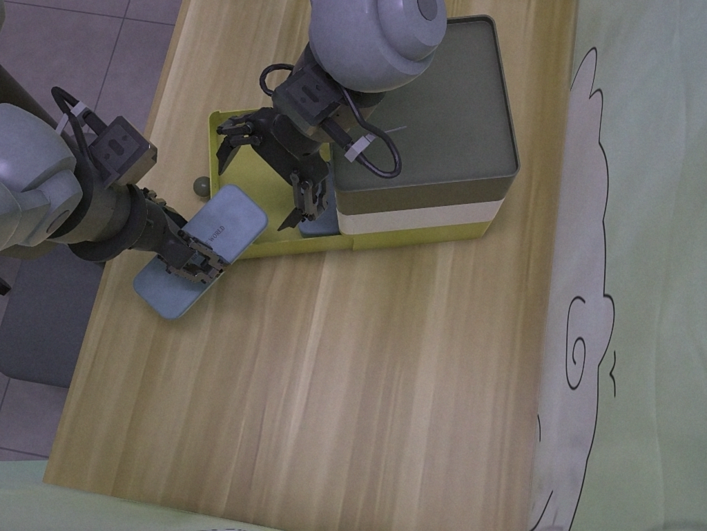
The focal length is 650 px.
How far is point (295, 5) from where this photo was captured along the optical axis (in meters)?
1.001

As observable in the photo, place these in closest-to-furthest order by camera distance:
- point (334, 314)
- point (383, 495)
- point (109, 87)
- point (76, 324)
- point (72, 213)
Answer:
point (72, 213)
point (383, 495)
point (334, 314)
point (76, 324)
point (109, 87)

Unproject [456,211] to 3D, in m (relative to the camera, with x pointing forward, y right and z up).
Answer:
(0.776, 0.122, 0.064)

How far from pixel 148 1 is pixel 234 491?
156.1cm

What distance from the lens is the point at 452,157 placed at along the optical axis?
0.705 metres

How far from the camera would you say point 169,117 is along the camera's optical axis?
0.955 m

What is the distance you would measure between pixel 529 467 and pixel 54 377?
0.988 metres

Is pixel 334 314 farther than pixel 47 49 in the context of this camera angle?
No

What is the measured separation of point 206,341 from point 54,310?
67.4 cm

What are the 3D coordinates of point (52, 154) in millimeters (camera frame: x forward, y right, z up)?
(438, -202, 74)

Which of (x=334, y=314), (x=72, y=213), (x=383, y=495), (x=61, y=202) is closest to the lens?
(x=61, y=202)

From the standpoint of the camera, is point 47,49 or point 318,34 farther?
point 47,49

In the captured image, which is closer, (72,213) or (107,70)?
(72,213)

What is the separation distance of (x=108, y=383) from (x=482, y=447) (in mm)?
487

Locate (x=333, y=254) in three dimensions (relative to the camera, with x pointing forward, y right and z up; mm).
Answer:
(891, -27, 15)

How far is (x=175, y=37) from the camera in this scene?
3.252 feet

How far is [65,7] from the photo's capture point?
6.196 ft

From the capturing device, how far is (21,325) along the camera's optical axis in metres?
1.371

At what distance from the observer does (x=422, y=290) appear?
0.874 metres

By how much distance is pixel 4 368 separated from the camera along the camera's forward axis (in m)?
1.349

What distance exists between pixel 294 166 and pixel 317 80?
0.446 feet

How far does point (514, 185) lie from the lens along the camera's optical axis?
911mm

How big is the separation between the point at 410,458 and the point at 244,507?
0.702ft
